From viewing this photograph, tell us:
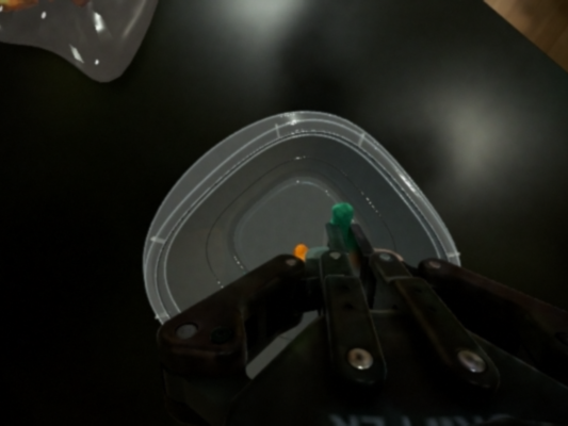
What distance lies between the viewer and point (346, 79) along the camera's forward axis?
22.7 cm

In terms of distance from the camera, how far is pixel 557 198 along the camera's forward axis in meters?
0.243

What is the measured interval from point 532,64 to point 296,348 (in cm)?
28.5

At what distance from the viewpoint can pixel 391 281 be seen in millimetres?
98

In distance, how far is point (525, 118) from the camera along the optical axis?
23.1 cm

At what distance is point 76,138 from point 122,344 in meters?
0.172

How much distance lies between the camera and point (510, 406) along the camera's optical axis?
62 mm

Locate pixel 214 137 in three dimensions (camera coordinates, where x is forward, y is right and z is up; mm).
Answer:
(235, -52, 58)

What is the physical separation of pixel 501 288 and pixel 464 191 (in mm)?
166

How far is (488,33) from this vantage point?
22.0 cm

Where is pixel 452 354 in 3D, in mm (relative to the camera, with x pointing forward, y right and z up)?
(68, 40, -33)

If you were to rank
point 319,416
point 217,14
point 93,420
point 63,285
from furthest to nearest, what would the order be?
point 93,420 → point 63,285 → point 217,14 → point 319,416

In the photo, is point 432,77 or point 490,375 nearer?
point 490,375

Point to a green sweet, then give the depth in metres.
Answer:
(341, 217), 0.157 metres

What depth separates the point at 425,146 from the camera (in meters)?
0.235

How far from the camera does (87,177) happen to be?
24.1 centimetres

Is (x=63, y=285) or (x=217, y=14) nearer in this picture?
(x=217, y=14)

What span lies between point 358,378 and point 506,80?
0.269 metres
